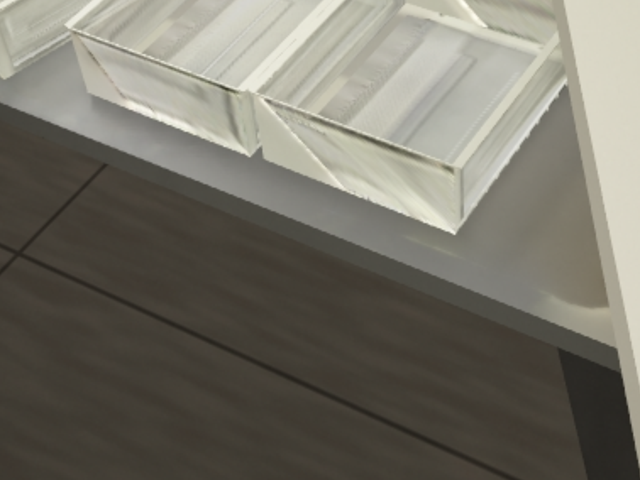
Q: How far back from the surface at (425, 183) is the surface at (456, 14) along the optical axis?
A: 0.27 meters
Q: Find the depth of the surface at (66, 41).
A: 1.58 meters
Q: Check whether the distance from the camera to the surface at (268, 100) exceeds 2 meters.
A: No
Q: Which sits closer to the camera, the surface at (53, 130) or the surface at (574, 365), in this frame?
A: The surface at (53, 130)
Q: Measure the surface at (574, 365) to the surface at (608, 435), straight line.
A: 0.24 meters
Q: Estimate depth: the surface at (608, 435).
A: 1.71 meters
